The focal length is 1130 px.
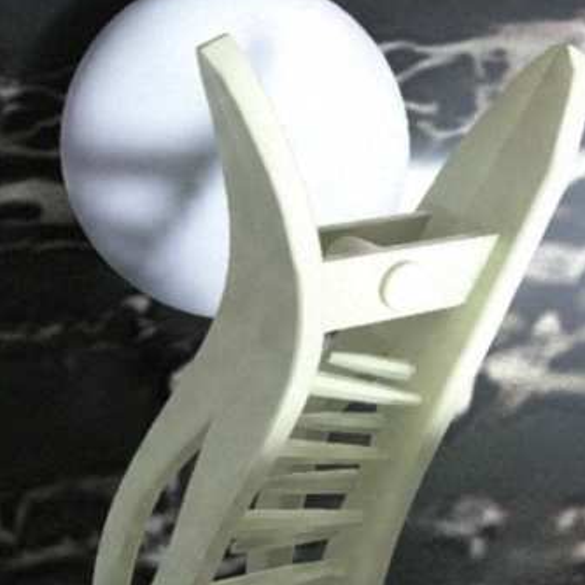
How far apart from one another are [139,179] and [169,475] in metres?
0.062

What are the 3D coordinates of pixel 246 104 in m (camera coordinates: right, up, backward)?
(-0.003, 0.014, -0.080)

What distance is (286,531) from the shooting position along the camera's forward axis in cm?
9.0

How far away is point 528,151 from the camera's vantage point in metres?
0.092

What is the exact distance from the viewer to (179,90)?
0.149 m

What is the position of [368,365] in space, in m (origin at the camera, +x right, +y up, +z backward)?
(0.006, -0.006, -0.092)

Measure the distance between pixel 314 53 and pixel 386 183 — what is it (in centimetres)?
2.1

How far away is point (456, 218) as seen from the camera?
0.320ft

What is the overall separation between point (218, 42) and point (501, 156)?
27mm

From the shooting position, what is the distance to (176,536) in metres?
0.089

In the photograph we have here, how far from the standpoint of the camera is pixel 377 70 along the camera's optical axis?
156 mm

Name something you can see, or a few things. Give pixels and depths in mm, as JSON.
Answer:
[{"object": "pale yellow-green hair clip", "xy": [454, 281], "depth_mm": 90}]

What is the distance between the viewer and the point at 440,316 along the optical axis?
9.3 cm

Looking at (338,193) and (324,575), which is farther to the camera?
(338,193)

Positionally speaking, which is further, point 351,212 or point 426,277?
point 351,212

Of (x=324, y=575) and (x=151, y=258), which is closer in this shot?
(x=324, y=575)

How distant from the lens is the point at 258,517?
3.47 inches

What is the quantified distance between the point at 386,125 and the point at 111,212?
0.040 metres
